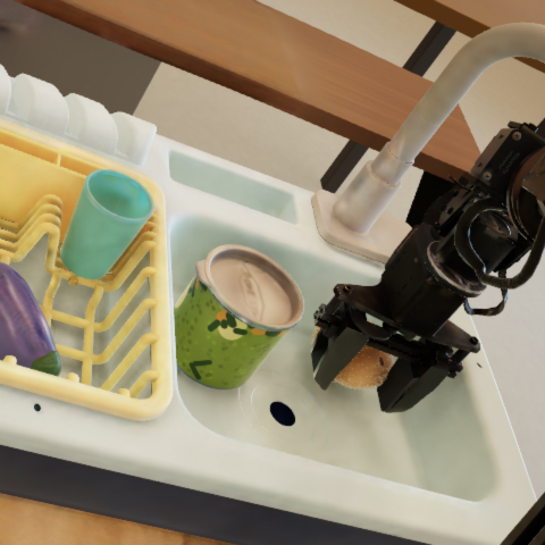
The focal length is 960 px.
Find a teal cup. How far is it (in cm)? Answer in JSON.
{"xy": [103, 212], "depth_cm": 50.4}
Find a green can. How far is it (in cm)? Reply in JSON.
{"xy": [210, 326], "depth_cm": 53.9}
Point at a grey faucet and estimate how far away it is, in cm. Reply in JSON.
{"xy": [384, 182], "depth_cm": 62.0}
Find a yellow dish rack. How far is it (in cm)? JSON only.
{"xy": [17, 154], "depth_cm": 52.8}
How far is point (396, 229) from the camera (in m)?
0.67
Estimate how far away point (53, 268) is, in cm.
53.4
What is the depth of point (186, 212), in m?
0.58
